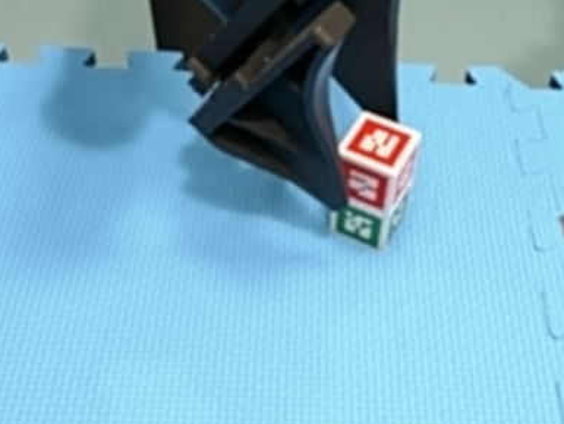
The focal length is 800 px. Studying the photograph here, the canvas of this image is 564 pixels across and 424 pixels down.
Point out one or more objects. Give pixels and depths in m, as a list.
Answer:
- red cube [380,178]: 0.400 m
- green cube [365,229]: 0.435 m

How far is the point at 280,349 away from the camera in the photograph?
1.321ft

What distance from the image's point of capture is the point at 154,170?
0.479 meters

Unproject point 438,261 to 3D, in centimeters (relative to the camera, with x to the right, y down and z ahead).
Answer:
(8.7, 2.8, 43.8)

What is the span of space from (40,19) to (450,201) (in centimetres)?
108.1

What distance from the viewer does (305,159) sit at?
1.252 ft

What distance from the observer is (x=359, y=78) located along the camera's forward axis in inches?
16.66

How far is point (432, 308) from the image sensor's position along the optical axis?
1.372ft

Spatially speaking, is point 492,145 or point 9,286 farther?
point 492,145

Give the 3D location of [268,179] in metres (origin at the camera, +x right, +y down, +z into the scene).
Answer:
(-0.007, -0.019, 0.476)

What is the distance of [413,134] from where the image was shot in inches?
16.16

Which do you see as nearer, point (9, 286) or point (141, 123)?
point (9, 286)

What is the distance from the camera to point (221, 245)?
17.49 inches

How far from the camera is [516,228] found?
45.4 centimetres

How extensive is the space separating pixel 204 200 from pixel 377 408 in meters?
0.159

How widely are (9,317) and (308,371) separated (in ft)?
0.504

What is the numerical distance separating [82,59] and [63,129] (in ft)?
0.210
